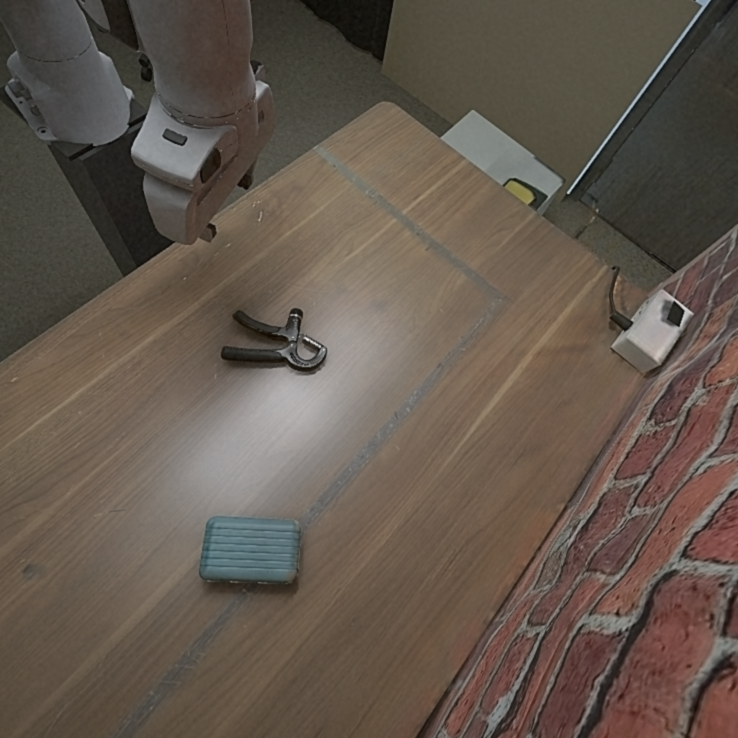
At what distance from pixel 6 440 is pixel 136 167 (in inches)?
22.43

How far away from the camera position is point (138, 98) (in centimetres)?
204.1

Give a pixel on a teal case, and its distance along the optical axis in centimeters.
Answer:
[253, 554], 57.4 centimeters

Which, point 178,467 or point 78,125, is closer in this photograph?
point 178,467

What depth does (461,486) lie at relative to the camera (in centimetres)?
69.4

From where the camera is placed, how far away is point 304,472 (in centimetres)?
66.9

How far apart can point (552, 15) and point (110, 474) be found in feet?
6.61

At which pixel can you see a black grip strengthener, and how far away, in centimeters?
(293, 325), 73.4 centimeters

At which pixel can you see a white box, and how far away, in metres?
(651,341), 0.790 metres

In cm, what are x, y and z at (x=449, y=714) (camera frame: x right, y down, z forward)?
(9.0, 38.5, 52.3)

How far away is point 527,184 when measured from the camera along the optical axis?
67.43 inches

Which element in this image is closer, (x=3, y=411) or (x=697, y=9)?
(x=3, y=411)

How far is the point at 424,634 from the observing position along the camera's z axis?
2.003ft

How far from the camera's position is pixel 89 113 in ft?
2.60

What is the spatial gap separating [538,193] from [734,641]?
1691mm

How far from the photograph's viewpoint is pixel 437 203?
90.1cm

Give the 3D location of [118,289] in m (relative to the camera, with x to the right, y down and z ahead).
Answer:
(-0.390, -0.124, 0.737)

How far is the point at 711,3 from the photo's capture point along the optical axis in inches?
57.03

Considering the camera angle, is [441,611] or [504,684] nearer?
[504,684]

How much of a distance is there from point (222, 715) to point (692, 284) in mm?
1131
